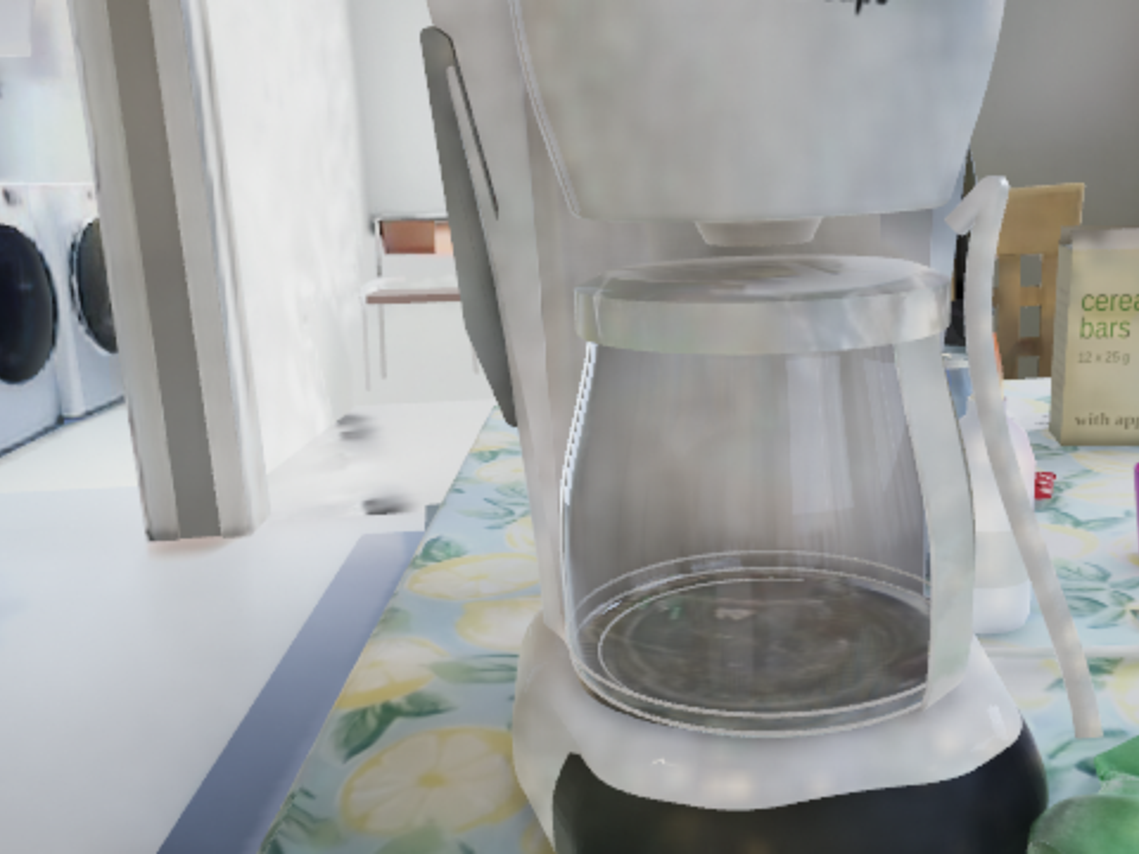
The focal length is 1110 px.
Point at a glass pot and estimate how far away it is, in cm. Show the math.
Position in the image: (746, 520)
Opposite edges: (767, 256), (767, 737)
Span in the image = 737 − 256 = 481 px
Real span ≈ 15.0 cm
Distance from the camera = focal length × real span ÷ span in the image = 1110 × 15.0 ÷ 481 = 34.6 cm
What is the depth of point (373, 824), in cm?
40.3
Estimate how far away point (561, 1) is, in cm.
30.9
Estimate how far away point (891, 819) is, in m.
0.326
